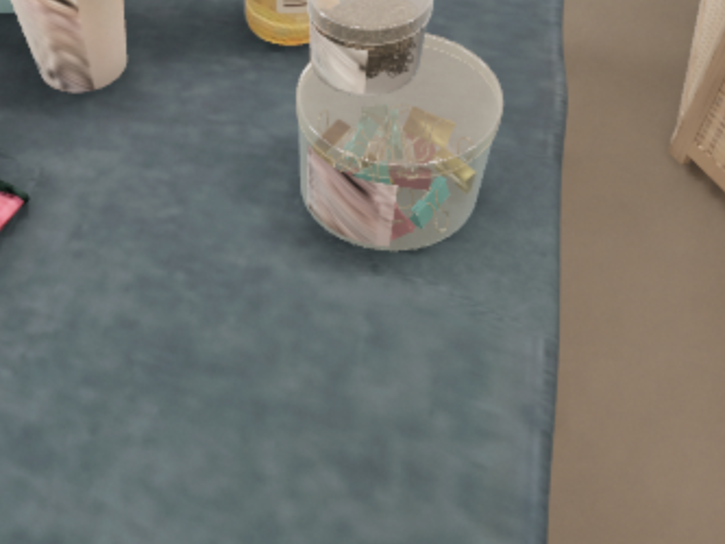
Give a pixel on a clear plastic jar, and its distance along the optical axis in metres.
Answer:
[421,218], 0.474 metres

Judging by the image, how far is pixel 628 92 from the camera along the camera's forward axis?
5.629ft

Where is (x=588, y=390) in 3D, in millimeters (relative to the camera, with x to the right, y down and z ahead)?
(309, 165, 1323)

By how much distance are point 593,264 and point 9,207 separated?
112.2 cm

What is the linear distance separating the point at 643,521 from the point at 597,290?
14.31 inches

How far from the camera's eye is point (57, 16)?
0.507 metres

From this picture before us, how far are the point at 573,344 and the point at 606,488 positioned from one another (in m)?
0.222

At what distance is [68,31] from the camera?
1.698 ft

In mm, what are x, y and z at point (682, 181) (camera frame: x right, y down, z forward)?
(517, -149, 1584)

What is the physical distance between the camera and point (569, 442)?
1.271 m

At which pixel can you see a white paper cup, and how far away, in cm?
(57, 35), 51.9 cm

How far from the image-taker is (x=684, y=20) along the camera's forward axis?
6.076 ft

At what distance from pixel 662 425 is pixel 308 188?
94.7 centimetres

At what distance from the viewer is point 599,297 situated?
142.6cm

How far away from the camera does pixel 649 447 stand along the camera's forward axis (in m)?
1.276

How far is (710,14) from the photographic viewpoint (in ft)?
5.487
